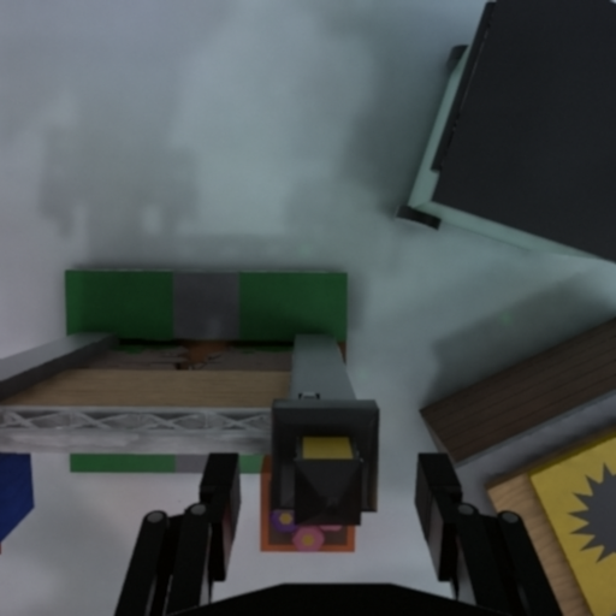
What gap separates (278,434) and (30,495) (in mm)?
132

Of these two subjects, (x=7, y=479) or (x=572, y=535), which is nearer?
(x=7, y=479)

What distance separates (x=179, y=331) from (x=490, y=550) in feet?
0.923

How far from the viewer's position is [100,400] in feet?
0.781

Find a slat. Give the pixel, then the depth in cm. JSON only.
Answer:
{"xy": [93, 388], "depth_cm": 25.9}

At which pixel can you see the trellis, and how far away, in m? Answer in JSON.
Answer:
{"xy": [93, 438], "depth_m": 0.193}

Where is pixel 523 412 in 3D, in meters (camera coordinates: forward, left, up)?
(0.312, -0.121, -0.058)

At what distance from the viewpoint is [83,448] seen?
0.635 feet

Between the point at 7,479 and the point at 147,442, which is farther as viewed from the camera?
the point at 7,479

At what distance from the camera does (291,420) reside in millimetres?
175

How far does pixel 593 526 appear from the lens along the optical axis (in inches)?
10.24

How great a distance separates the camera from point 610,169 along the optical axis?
25.8 cm

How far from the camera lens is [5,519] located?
0.219 meters

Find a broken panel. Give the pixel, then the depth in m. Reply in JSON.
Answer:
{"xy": [157, 362], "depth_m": 0.321}

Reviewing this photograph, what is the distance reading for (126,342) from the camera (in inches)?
14.95

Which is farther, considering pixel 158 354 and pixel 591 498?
pixel 158 354

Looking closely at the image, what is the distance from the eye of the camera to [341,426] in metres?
0.175

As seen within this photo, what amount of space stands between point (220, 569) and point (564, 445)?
0.195 m

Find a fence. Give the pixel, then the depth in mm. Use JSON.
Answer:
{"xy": [155, 319], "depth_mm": 373}

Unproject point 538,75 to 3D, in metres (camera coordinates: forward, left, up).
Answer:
(0.254, -0.105, 0.107)

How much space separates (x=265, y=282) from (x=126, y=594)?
10.55 inches

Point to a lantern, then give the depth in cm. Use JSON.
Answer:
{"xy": [320, 471], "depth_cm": 15.2}
